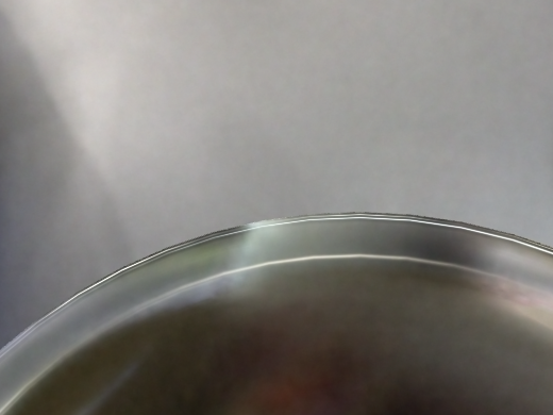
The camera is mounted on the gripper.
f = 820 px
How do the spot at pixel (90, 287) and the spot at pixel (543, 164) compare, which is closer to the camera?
the spot at pixel (90, 287)
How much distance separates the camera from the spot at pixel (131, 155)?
~27.0 cm
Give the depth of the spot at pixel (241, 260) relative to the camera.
~14.4 cm
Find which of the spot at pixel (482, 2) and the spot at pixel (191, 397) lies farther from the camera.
the spot at pixel (482, 2)
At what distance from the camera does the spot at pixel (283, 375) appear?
~18.8 cm
